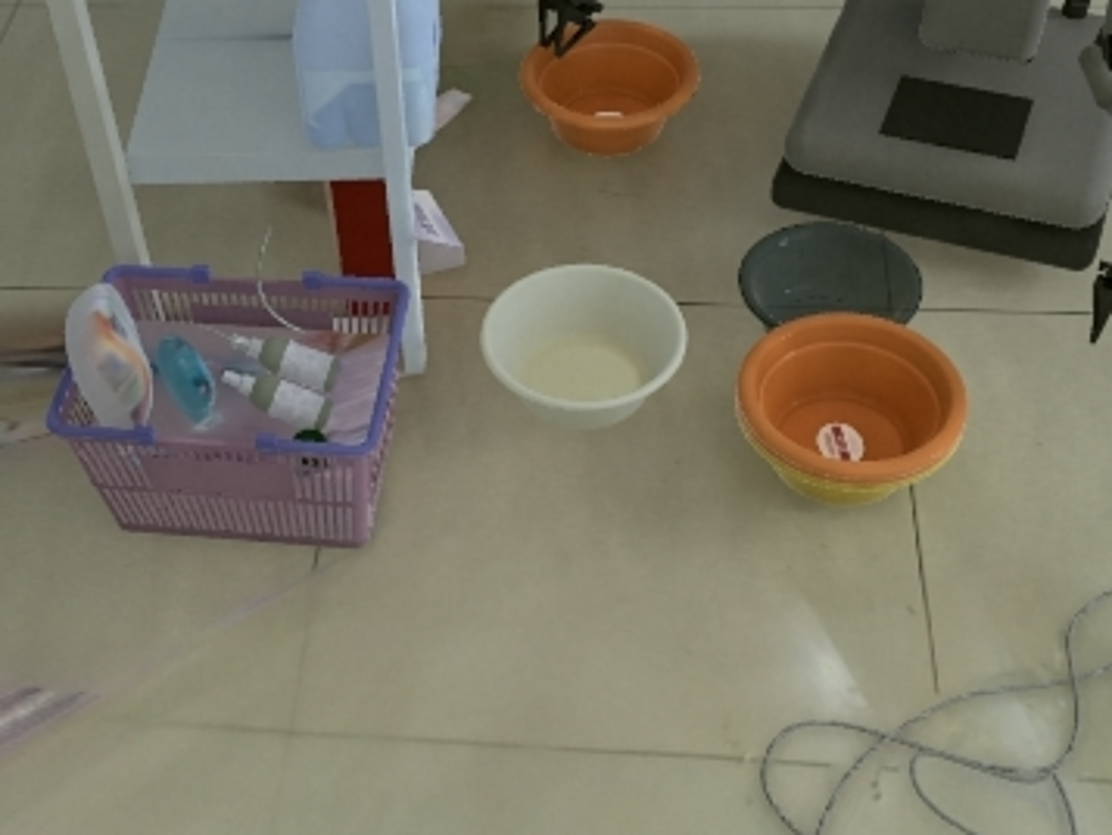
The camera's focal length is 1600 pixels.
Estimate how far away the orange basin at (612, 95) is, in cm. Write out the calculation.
Physical size: about 26.3 cm
Edge pixels: (554, 132), (658, 28)
Size in pixels = sqrt((658 - 554)^2 + (132 - 28)^2) = 147 px
Depth = focal length * physical size / size in pixels = 1600 * 26.3 / 147 = 286.3 cm
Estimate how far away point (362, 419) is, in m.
2.14
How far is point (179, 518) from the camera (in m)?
2.21
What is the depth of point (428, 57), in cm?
207.0
